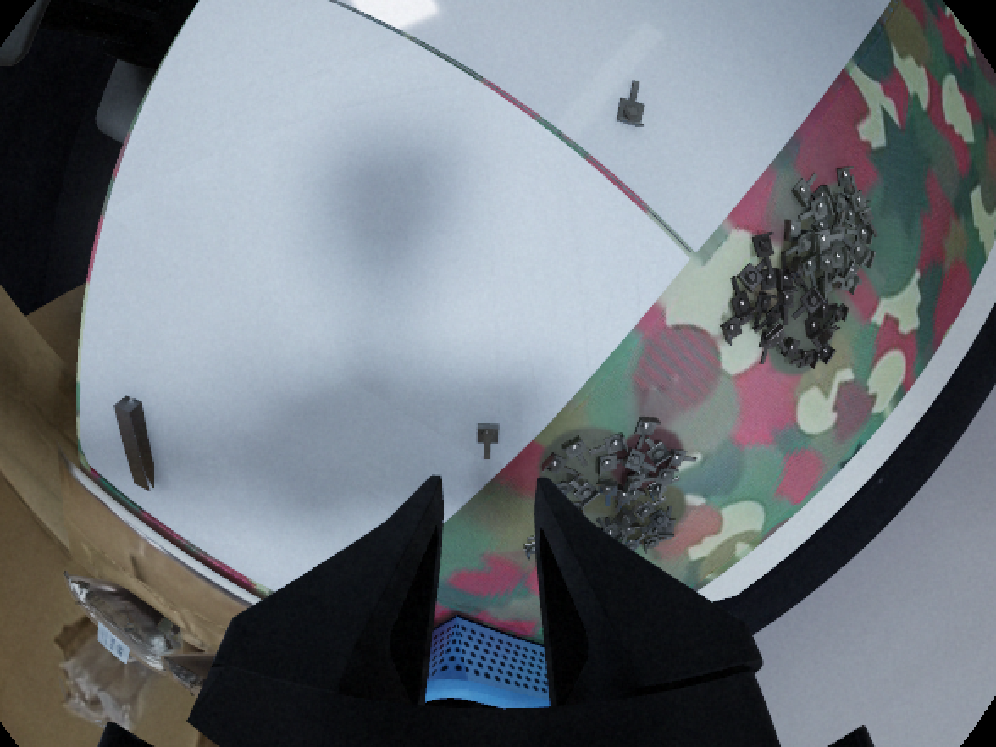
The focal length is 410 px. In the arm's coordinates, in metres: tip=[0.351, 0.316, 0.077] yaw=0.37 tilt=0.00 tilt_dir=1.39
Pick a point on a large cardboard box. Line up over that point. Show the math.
Large cardboard box: at (116, 541)
Where the gripper would land: (489, 429)
Error right in the picture ≈ -0.271 m
Error up in the picture ≈ -0.115 m
Picture right, in the arm's axes = (cos(yaw), sin(yaw)) = (cos(0.37), sin(0.37)) = (0.932, 0.362)
Picture up, in the arm's axes = (-sin(yaw), cos(yaw)) = (-0.362, 0.932)
Move = error right × picture right + error up × picture up = -0.271 × (0.932, 0.362) + (-0.115) × (-0.362, 0.932) = (-0.211, -0.205) m
Target = tip + move = (0.351, 0.316) + (-0.211, -0.205) = (0.140, 0.111) m
Length of the move = √((-0.211)² + (-0.205)²) = 0.294 m
Lined up before moving (within 0.02 m)? 0.294 ≥ 0.02, so no
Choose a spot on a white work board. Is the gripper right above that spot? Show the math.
White work board: at (283, 165)
Where the gripper would land: (489, 429)
Error right in the picture ≈ -0.068 m
Error up in the picture ≈ 0.094 m
Picture right, in the arm's axes = (cos(yaw), sin(yaw)) = (cos(0.37), sin(0.37)) = (0.932, 0.362)
Picture up, in the arm's axes = (-sin(yaw), cos(yaw)) = (-0.362, 0.932)
Move = error right × picture right + error up × picture up = -0.068 × (0.932, 0.362) + 0.094 × (-0.362, 0.932) = (-0.097, 0.063) m
Target = tip + move = (0.351, 0.316) + (-0.097, 0.063) = (0.254, 0.379) m
Length of the move = √((-0.097)² + 0.063²) = 0.116 m
Lined up (within 0.02 m)? 0.116 ≥ 0.02, so no
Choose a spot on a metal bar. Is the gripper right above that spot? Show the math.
Metal bar: at (134, 449)
Where the gripper would land: (489, 429)
Error right in the picture ≈ -0.175 m
Error up in the picture ≈ -0.018 m
Picture right, in the arm's axes = (cos(yaw), sin(yaw)) = (cos(0.37), sin(0.37)) = (0.932, 0.362)
Picture up, in the arm's axes = (-sin(yaw), cos(yaw)) = (-0.362, 0.932)
Move = error right × picture right + error up × picture up = -0.175 × (0.932, 0.362) + (-0.018) × (-0.362, 0.932) = (-0.157, -0.080) m
Target = tip + move = (0.351, 0.316) + (-0.157, -0.080) = (0.194, 0.236) m
Length of the move = √((-0.157)² + (-0.080)²) = 0.176 m
Lined up (within 0.02 m)? 0.176 ≥ 0.02, so no
